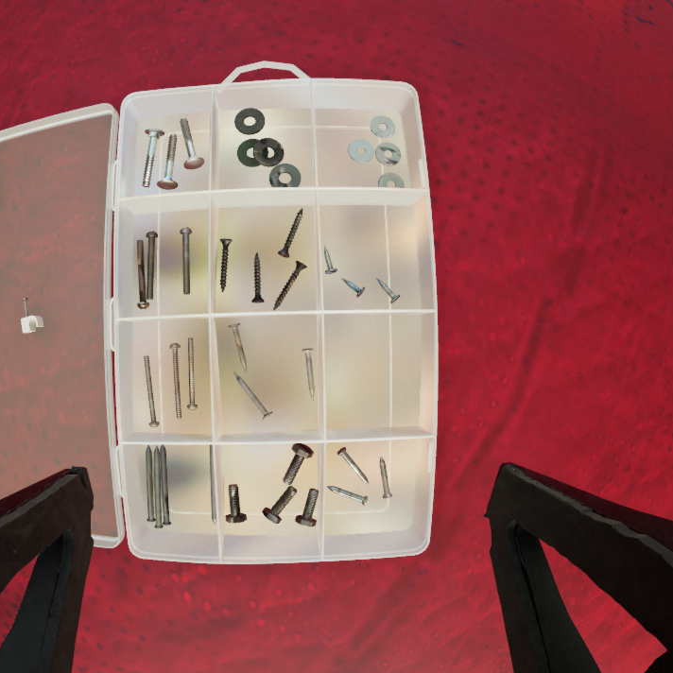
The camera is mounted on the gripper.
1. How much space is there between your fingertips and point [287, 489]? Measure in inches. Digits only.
5.5
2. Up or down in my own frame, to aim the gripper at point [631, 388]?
down
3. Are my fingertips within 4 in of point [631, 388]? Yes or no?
No
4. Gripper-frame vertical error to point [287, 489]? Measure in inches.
down 3.6
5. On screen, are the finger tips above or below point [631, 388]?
Below
